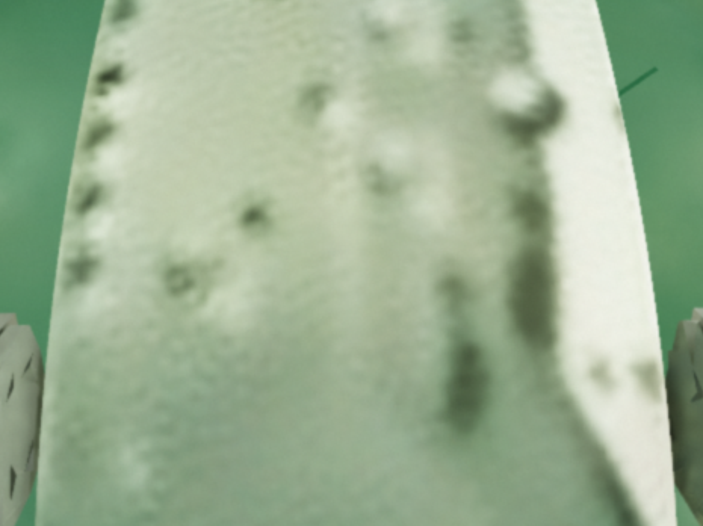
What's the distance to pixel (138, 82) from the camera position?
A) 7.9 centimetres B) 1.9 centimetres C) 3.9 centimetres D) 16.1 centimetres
A) 7.9 centimetres
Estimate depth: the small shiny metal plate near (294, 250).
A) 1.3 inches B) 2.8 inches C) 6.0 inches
B) 2.8 inches
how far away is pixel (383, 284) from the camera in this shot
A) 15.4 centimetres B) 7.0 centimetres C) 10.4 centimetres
B) 7.0 centimetres
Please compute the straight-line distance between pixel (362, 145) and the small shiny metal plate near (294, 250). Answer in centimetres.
1.3 centimetres.
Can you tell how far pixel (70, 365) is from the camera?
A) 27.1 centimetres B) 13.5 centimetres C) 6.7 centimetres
C) 6.7 centimetres
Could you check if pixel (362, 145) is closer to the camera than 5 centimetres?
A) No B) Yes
A) No
